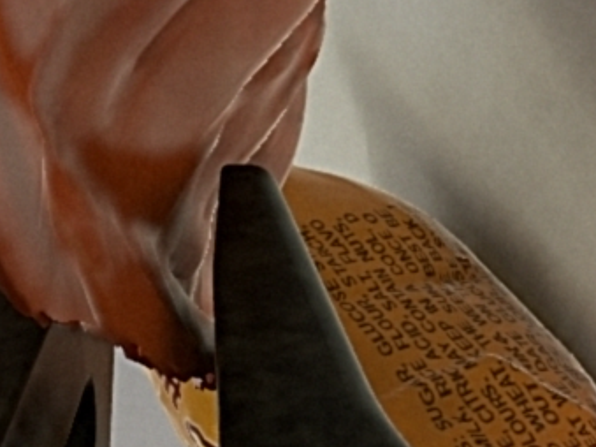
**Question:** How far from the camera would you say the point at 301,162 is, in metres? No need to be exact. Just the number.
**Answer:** 0.49

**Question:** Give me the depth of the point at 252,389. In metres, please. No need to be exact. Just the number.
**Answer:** 0.08

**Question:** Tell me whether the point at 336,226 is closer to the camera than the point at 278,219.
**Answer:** No

